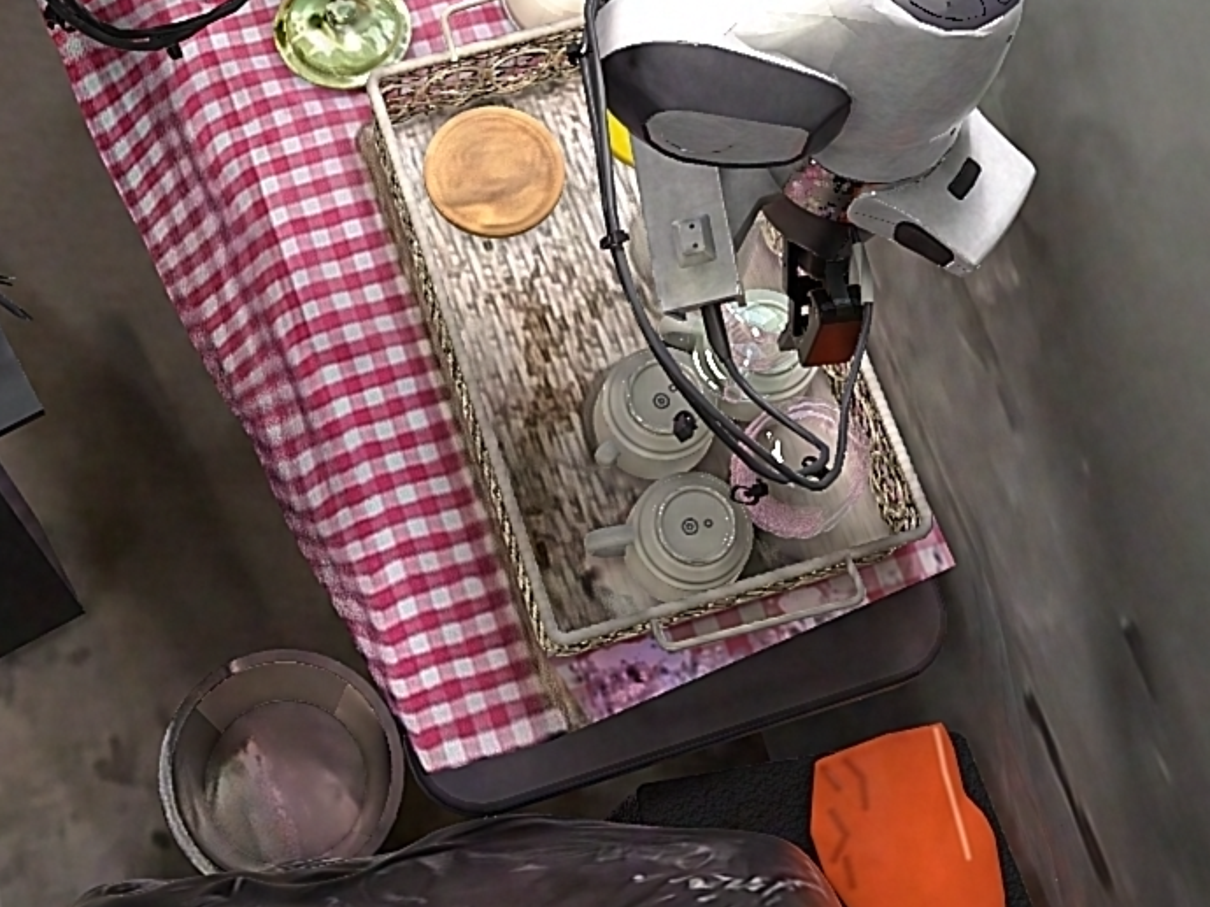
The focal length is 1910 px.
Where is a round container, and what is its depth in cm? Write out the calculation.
Location: (272, 800)
Edges: (157, 774), (401, 741)
Size in pixels = √((401 − 157)² + (774 − 741)²) = 246 px
Actual size ≈ 21.2 cm
Depth = focal length × actual size / size in pixels = 1910 × 21.2 / 246 = 164.6 cm
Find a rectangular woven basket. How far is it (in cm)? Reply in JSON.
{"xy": [546, 344], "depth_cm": 129.3}
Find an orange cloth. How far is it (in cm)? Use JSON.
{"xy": [909, 899], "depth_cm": 123.4}
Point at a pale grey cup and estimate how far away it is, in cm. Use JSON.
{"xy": [688, 549], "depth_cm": 119.4}
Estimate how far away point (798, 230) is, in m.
0.958
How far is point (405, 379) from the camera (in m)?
1.282
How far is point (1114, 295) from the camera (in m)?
0.932
